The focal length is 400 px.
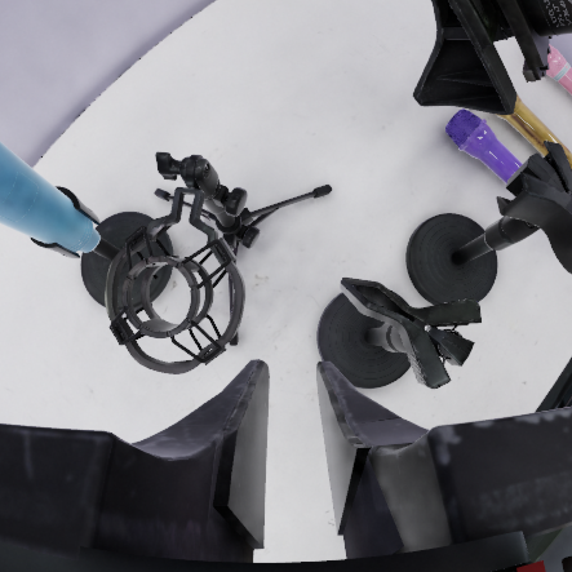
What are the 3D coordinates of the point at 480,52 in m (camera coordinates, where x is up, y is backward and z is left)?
(0.129, -0.173, -0.103)

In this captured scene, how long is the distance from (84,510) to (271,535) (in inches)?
17.64

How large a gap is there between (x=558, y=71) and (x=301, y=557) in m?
0.742

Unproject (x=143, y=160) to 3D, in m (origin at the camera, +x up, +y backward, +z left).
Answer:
(0.156, -0.457, 0.176)

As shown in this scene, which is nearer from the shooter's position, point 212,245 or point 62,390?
point 212,245

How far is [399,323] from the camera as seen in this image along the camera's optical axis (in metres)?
0.200

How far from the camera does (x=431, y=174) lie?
44.3 cm

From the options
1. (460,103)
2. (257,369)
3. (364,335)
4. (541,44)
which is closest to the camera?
(257,369)

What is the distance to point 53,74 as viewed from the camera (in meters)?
0.391

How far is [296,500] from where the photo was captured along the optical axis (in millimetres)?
397

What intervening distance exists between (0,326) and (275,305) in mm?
370

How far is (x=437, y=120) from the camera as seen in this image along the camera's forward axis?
45.4cm

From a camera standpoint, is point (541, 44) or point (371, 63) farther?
point (371, 63)

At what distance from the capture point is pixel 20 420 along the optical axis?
41.8cm

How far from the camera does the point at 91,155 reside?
1.515 ft

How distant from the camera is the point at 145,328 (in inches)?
9.16

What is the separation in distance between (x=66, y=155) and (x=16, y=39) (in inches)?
7.16
